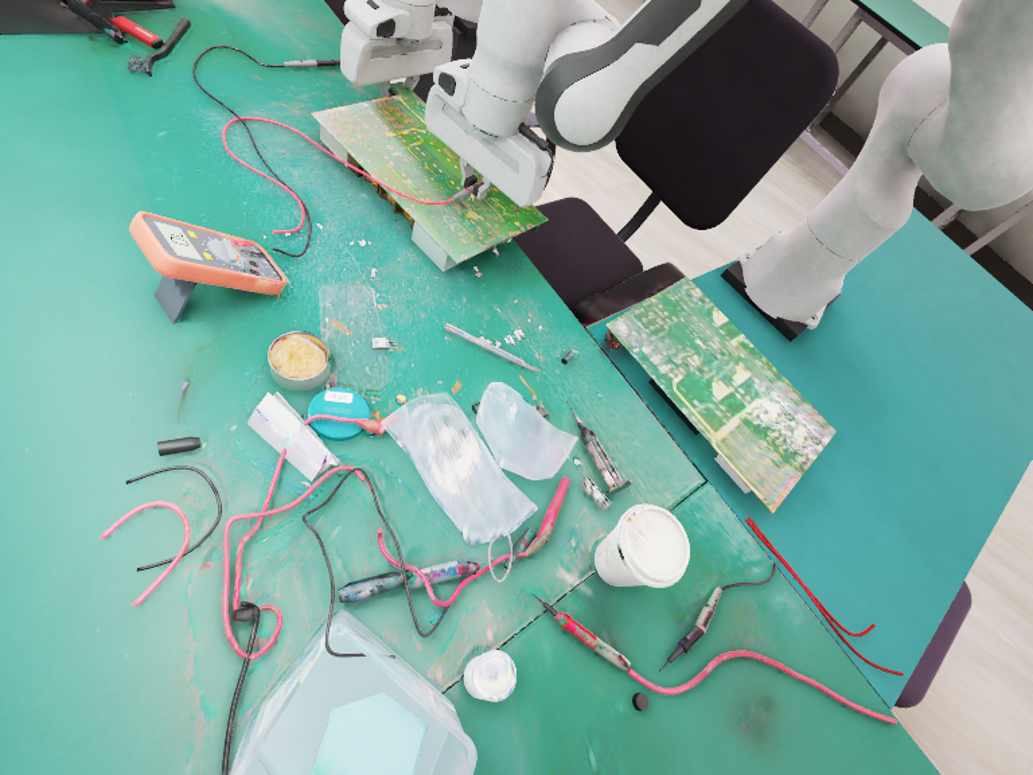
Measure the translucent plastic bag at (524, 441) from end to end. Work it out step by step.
True size ≈ 12.2 cm
Edges: (478, 407), (560, 468)
Size in the image = sqrt((560 - 478)^2 + (468 - 407)^2) = 102 px
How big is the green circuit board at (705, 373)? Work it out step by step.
True size ≈ 32.9 cm
Edges: (640, 304), (802, 475)
Size in the image = sqrt((802 - 640)^2 + (475 - 304)^2) = 236 px
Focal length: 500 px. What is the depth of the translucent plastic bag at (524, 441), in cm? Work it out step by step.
Depth = focal length * true size / size in the image = 500 * 12.2 / 102 = 59.8 cm
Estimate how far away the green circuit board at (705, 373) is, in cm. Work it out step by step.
Depth = focal length * true size / size in the image = 500 * 32.9 / 236 = 69.7 cm
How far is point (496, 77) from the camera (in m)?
0.580
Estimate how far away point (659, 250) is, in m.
2.167
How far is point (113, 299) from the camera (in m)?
0.558
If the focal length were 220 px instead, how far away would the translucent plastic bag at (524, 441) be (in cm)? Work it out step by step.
Depth = focal length * true size / size in the image = 220 * 12.2 / 102 = 26.3 cm
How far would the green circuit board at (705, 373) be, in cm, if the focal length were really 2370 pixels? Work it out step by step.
Depth = focal length * true size / size in the image = 2370 * 32.9 / 236 = 330.4 cm
